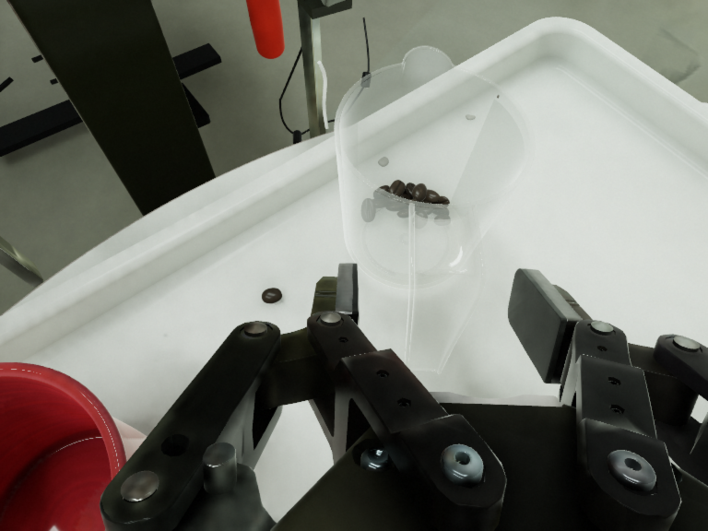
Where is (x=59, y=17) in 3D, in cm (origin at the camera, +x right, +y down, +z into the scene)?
(-16.2, -13.7, 26.4)

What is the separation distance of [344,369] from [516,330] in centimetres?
8.6

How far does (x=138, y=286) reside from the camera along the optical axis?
243mm

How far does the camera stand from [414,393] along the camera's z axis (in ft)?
0.296

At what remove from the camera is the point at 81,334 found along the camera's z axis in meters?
0.237

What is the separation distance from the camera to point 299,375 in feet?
0.388

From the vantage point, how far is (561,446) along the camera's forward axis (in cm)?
8.9

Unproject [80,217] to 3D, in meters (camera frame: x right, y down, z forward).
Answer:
(-0.645, -0.114, 1.131)

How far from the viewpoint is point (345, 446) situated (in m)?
0.105

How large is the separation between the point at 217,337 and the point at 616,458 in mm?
200

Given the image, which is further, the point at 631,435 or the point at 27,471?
the point at 27,471

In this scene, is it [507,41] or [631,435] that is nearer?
[631,435]

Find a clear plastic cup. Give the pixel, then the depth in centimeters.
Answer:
(478, 123), 22.7 centimeters

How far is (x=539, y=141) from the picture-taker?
1.014 feet

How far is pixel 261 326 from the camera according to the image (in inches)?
4.62

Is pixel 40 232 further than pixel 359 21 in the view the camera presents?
No

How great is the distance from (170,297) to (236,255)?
1.59 inches

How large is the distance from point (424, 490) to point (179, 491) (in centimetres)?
3.8
